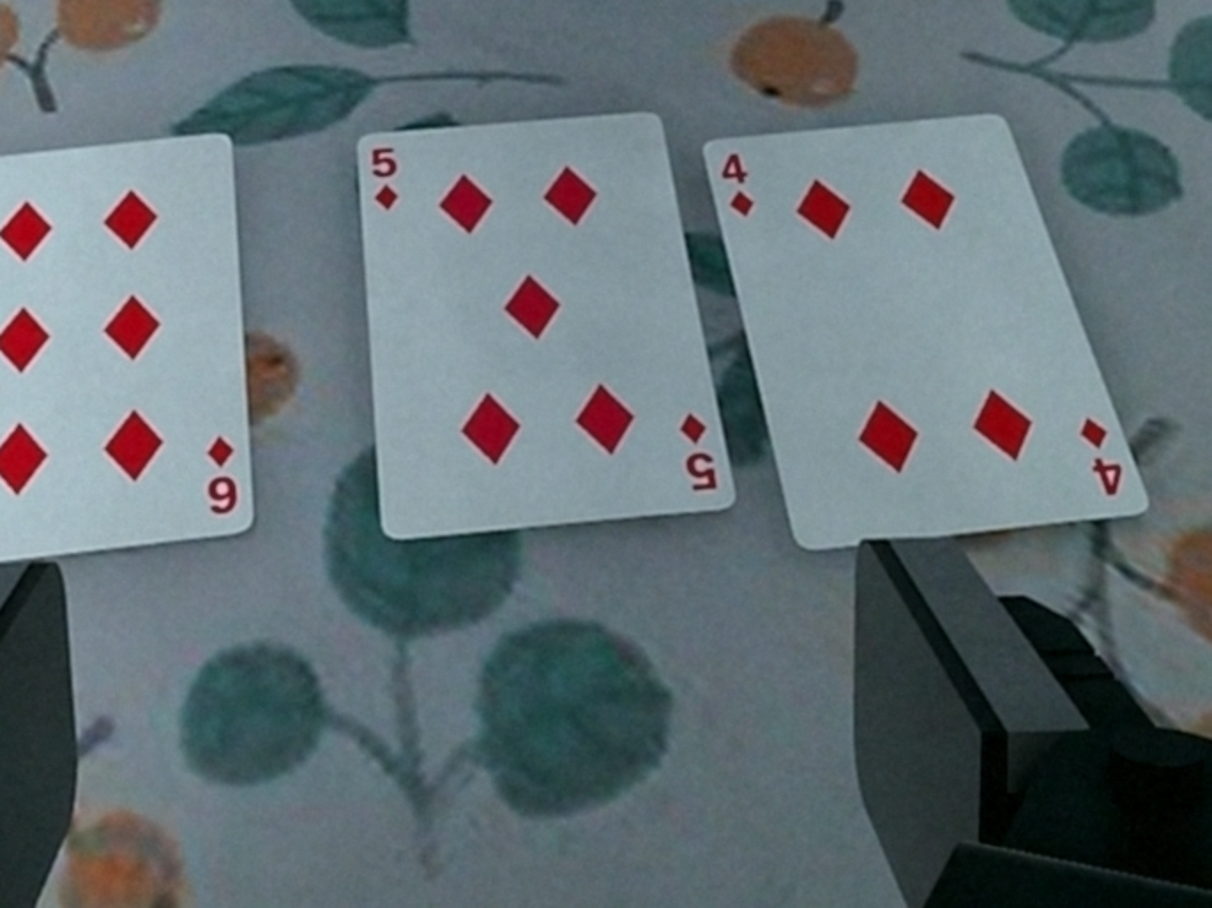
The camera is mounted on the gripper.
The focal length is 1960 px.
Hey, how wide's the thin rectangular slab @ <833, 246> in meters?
0.057 metres.
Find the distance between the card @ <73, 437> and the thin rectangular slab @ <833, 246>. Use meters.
0.135 metres.
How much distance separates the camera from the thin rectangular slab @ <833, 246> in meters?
0.346 metres.
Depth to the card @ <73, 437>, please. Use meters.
0.326 metres.
